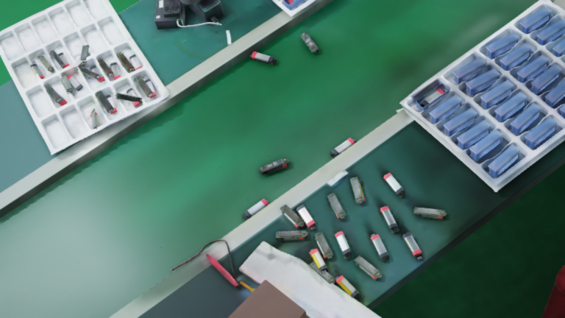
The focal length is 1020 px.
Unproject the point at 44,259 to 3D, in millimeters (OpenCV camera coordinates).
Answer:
(-536, 226, 2300)

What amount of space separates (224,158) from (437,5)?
2.227 feet

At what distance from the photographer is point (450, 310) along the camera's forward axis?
9.454ft

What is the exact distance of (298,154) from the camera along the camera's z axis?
2.37 metres

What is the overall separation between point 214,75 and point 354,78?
347 millimetres

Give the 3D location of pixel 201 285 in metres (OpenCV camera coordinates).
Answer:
(-0.172, 0.269, 2.177)

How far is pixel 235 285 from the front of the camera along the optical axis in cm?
215.5

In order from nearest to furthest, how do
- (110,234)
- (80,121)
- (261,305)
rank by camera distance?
(261,305) < (110,234) < (80,121)

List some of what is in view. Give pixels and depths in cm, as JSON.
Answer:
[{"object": "battery module", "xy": [395, 228], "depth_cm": 218.7}, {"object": "blue housing", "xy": [484, 79], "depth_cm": 232.9}]

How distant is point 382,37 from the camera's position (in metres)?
2.54

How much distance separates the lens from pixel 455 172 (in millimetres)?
2253

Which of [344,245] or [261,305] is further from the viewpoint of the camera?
[344,245]

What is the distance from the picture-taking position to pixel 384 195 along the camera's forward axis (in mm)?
2244

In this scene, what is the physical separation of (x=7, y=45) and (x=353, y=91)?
0.92 m

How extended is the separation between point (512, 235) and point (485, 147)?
2.766 feet

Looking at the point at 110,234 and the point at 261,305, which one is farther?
the point at 110,234

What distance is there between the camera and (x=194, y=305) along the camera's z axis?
2151 millimetres

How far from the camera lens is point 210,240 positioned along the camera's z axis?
2.27 m
